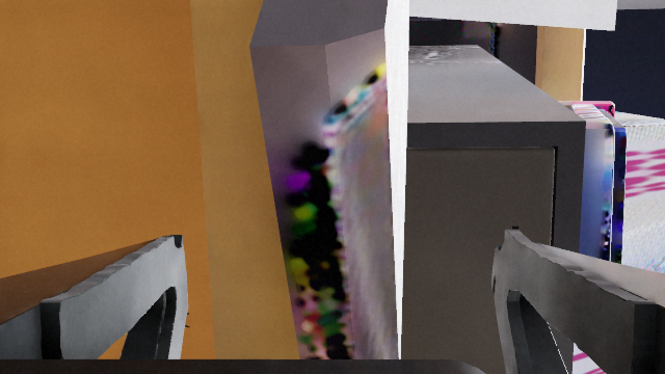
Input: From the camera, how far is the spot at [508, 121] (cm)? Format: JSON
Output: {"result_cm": 33}
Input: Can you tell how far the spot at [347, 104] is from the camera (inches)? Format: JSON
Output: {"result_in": 6}
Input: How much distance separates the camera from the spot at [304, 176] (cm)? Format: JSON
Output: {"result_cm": 15}
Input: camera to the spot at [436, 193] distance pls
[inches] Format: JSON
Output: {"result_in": 13}
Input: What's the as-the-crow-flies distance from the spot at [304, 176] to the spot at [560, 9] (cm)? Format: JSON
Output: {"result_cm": 30}
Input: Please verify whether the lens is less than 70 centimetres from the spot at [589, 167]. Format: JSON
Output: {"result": true}
